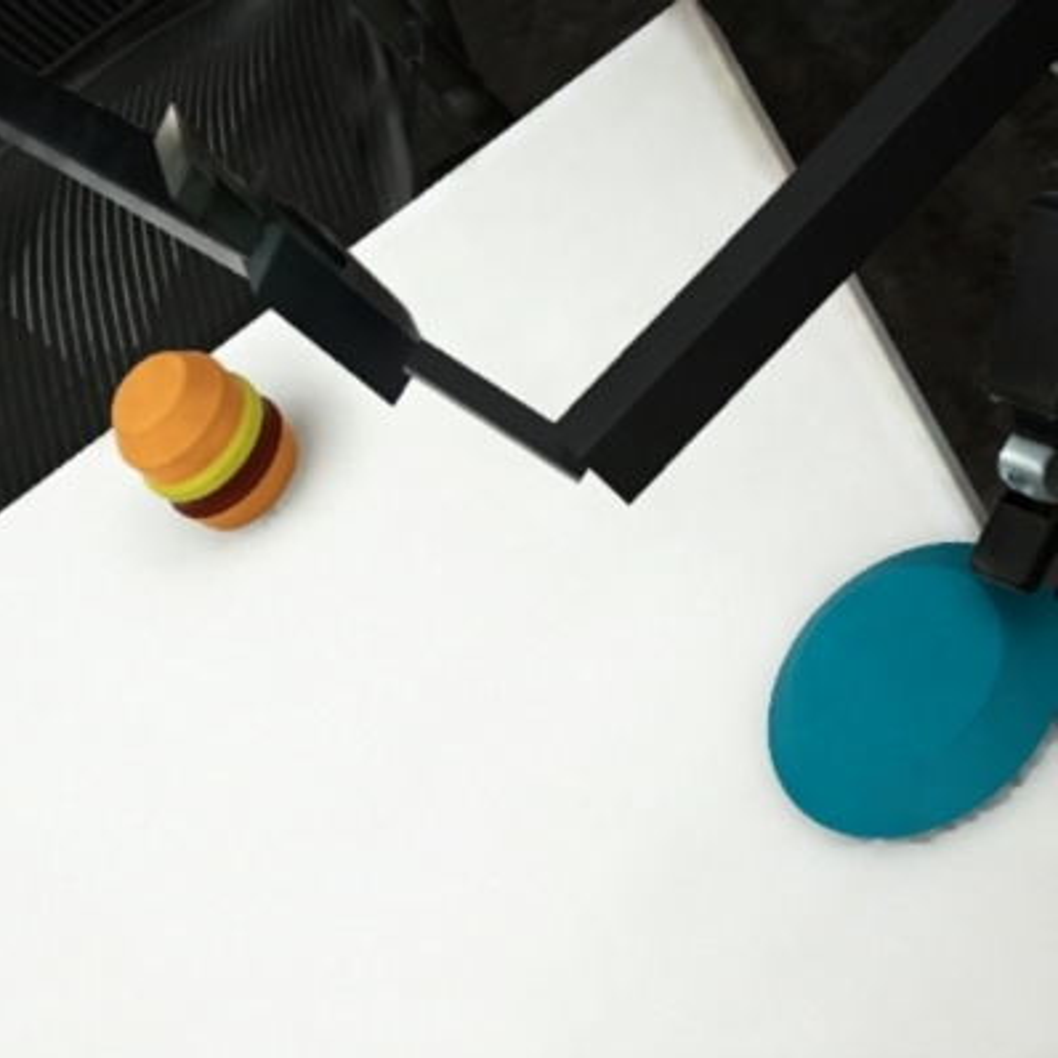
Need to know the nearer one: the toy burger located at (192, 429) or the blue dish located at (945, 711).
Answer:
The blue dish.
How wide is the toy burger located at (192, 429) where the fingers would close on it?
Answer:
Approx. 7.1 cm.
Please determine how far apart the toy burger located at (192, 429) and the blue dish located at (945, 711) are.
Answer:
Approx. 32.4 cm.
